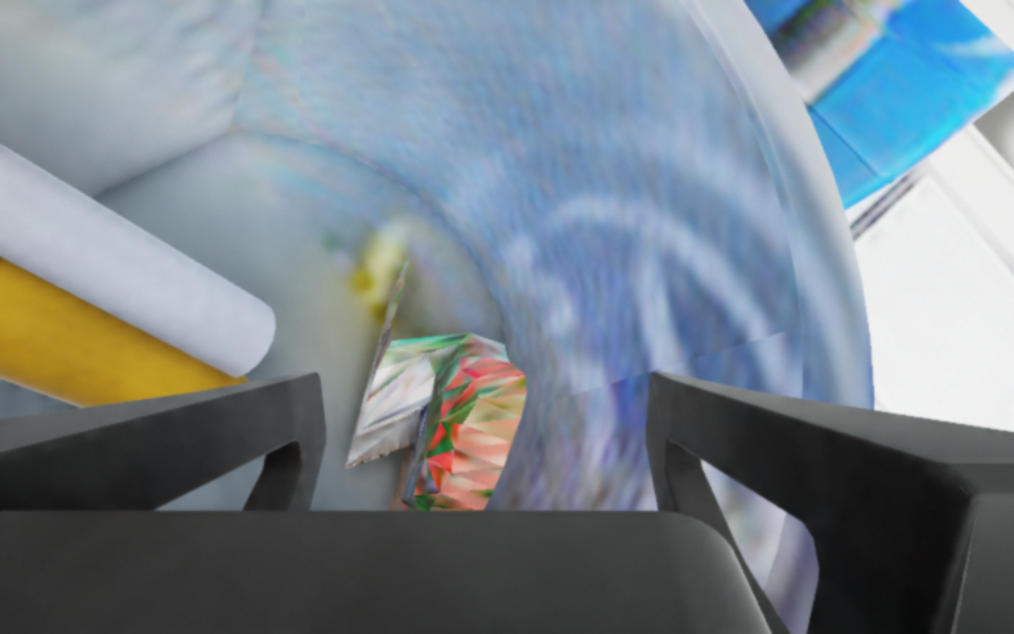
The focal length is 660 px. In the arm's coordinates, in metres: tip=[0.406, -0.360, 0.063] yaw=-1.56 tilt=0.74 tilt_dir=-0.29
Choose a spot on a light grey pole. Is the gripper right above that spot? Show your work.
Light grey pole: at (95, 256)
Going straight down, the gripper lands at: (393, 478)
Error right in the image ≈ -0.087 m
Error up in the image ≈ 0.044 m
Image right, in the arm's axes = (cos(yaw), sin(yaw)) = (cos(-1.56), sin(-1.56)) = (0.011, -1.000)
Image up, in the arm's axes = (-sin(yaw), cos(yaw)) = (1.000, 0.011)
Move = error right × image right + error up × image up = -0.087 × (0.011, -1.000) + 0.044 × (1.000, 0.011) = (0.043, 0.087) m
Goal = tip + move = (0.406, -0.360) + (0.043, 0.087) = (0.449, -0.273) m
Length of the move = √(0.043² + 0.087²) = 0.097 m
Lined up (within 0.02 m)? 0.097 ≥ 0.02, so no
